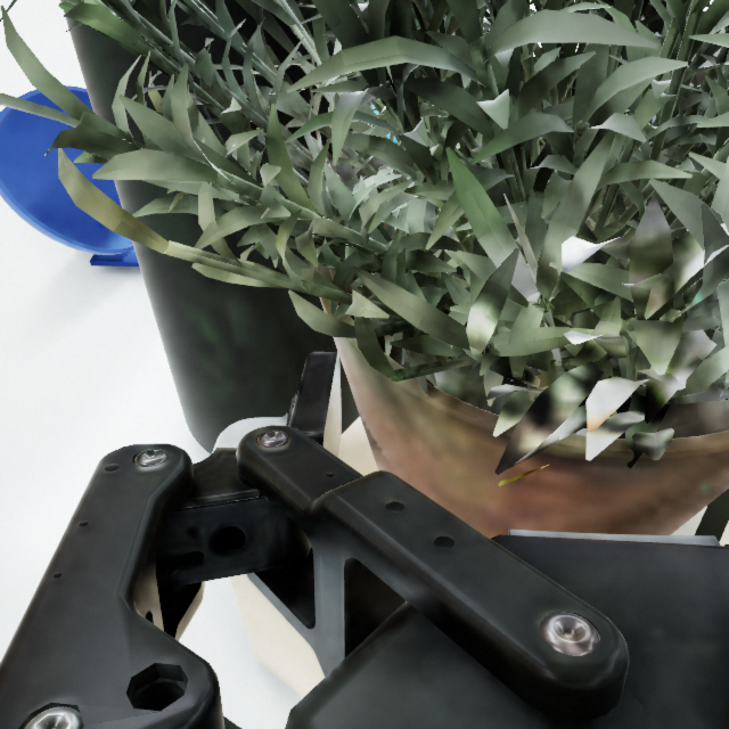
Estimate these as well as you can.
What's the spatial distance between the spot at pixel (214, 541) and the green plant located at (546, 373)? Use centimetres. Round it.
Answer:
6 centimetres
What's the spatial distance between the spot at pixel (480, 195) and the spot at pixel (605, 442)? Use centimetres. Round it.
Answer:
3 centimetres
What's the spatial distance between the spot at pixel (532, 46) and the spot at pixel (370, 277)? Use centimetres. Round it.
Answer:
5 centimetres
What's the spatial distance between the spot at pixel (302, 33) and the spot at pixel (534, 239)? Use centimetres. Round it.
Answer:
6 centimetres
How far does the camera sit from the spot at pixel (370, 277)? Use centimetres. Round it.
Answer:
8 centimetres
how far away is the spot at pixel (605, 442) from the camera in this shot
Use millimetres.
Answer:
75 millimetres
